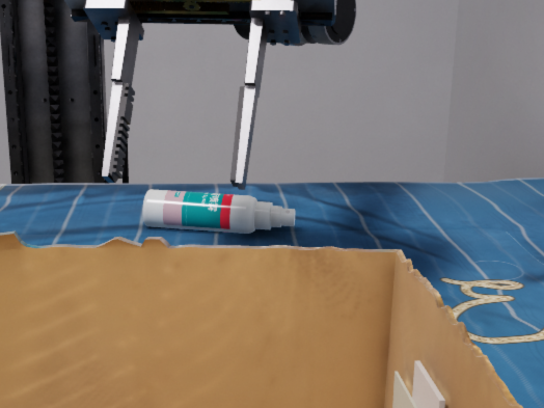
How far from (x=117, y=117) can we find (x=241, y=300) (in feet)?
0.44

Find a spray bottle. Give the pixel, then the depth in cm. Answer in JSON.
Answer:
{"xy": [238, 216], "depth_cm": 64.2}

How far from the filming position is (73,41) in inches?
41.08

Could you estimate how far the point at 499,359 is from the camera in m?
0.46

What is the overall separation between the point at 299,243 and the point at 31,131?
0.60 meters

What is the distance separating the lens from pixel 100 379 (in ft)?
1.09

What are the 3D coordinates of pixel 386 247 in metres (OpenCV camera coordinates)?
(0.097, 0.037, 0.633)

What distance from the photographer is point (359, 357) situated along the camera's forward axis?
33.9 cm

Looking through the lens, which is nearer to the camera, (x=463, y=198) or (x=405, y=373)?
(x=405, y=373)

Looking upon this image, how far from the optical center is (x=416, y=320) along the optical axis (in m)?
0.29

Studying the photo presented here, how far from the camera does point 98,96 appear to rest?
1037mm

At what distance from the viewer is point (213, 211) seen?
644 mm

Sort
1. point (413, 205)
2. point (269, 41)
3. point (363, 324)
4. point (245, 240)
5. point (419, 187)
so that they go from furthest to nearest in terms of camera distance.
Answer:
point (419, 187)
point (413, 205)
point (245, 240)
point (269, 41)
point (363, 324)

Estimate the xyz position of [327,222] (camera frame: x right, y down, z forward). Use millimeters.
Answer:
(51, 17, 689)

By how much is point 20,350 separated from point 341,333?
143 millimetres

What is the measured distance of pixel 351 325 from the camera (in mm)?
333

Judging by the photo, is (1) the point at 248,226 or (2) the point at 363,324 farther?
(1) the point at 248,226

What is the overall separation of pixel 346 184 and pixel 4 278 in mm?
533
